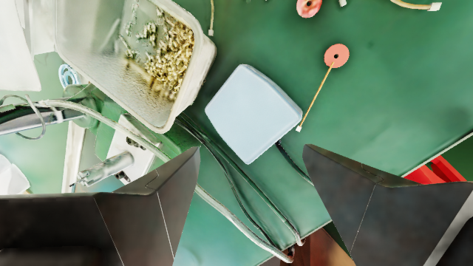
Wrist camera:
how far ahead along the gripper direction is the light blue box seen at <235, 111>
8.2 centimetres

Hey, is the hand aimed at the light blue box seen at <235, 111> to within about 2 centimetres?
yes

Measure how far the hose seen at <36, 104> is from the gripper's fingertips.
25.0 centimetres

